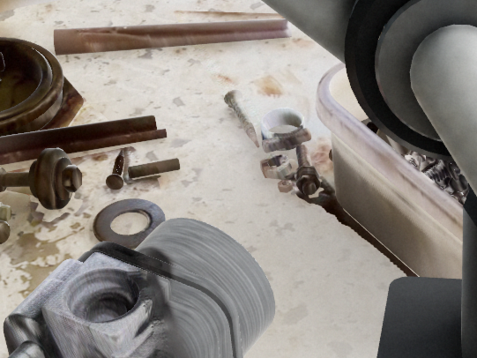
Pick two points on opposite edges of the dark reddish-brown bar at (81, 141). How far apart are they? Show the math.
True span ≈ 1.1 cm
Edge pixels: (79, 125), (83, 151)
Span in pixels = √((83 − 79)² + (151 − 125)²) = 26 px
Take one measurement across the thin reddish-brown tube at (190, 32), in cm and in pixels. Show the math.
True span ≈ 10.8 cm
Edge pixels: (53, 42), (290, 25)
Span in pixels = √((290 − 53)² + (42 − 25)²) = 238 px
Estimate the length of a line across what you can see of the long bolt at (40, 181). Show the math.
True span ≈ 2.1 cm
Edge pixels: (40, 152), (40, 203)
Span in pixels = 203 − 152 = 51 px
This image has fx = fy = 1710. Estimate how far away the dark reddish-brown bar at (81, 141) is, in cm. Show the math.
Distance = focal length × true span ÷ span in pixels = 1710 × 1.1 ÷ 26 = 72.3 cm
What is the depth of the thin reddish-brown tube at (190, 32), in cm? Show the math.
Distance = focal length × true span ÷ span in pixels = 1710 × 10.8 ÷ 238 = 77.6 cm
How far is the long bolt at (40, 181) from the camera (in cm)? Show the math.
Distance = focal length × true span ÷ span in pixels = 1710 × 2.1 ÷ 51 = 70.4 cm
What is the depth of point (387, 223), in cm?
66.0
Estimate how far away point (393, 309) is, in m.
0.50
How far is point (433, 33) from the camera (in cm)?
40.5
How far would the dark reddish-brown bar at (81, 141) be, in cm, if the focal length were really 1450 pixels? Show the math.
Distance = focal length × true span ÷ span in pixels = 1450 × 1.1 ÷ 26 = 61.3 cm
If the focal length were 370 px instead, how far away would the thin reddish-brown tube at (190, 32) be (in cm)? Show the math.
Distance = focal length × true span ÷ span in pixels = 370 × 10.8 ÷ 238 = 16.8 cm
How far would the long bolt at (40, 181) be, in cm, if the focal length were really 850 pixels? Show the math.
Distance = focal length × true span ÷ span in pixels = 850 × 2.1 ÷ 51 = 35.0 cm
